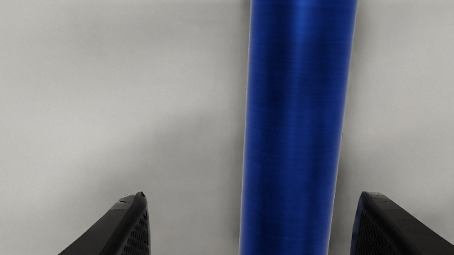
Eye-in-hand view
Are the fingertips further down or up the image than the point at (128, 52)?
down
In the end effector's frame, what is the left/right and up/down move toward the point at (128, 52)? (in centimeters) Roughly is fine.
4 cm left, then 3 cm up
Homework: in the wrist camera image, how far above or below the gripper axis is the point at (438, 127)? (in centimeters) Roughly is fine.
1 cm up
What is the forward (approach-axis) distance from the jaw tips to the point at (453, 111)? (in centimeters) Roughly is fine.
4 cm
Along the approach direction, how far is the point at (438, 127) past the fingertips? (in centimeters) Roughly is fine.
4 cm
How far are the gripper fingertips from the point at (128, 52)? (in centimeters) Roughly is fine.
7 cm
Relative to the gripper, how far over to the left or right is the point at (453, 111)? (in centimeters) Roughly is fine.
6 cm right
